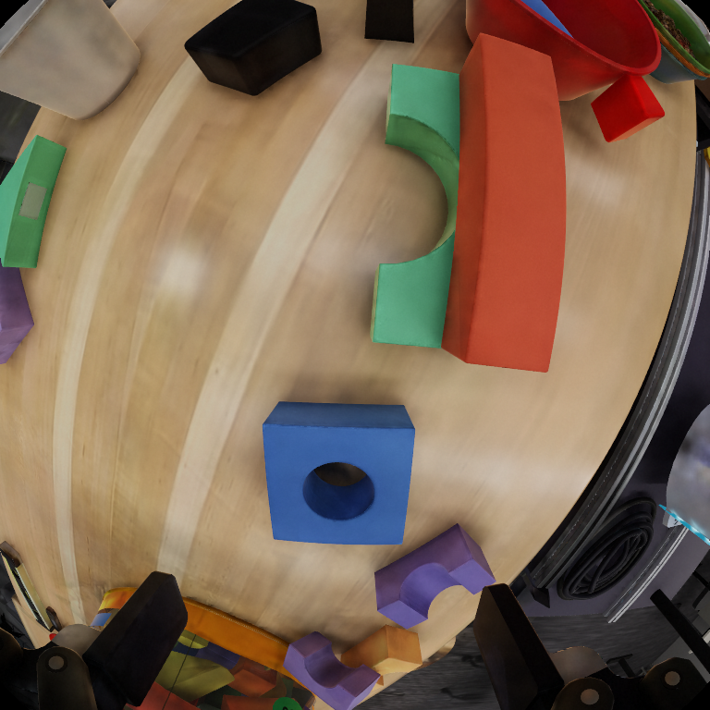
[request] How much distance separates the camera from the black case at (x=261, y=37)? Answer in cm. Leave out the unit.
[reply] 11.5
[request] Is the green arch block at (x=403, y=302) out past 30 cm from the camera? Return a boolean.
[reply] false
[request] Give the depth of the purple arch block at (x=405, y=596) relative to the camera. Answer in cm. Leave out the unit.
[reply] 18.3
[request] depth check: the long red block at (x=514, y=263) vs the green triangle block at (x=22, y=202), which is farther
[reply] green triangle block
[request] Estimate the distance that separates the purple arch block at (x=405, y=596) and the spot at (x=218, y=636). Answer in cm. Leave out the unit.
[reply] 17.9
